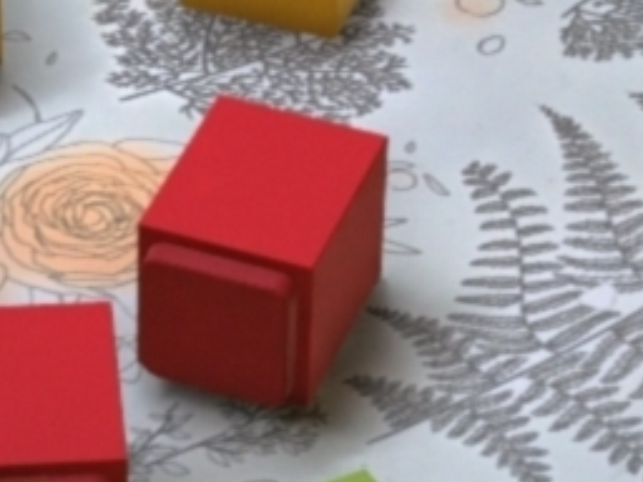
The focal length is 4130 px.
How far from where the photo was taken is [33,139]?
2.502 feet

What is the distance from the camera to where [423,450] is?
70.1 centimetres

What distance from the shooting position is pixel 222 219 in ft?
2.284

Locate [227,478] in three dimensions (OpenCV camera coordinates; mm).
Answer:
(-16, 40, 694)

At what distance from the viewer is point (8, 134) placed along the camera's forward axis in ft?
2.505

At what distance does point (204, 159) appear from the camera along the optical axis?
70.9 cm

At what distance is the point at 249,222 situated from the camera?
0.696 m

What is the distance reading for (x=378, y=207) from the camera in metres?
0.720

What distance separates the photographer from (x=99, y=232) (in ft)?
2.437

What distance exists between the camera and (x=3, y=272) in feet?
2.406

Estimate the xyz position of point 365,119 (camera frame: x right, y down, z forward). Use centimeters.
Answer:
(0.8, -2.3, 77.0)

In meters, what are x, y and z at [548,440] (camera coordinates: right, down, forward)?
(0.039, 0.034, 0.704)
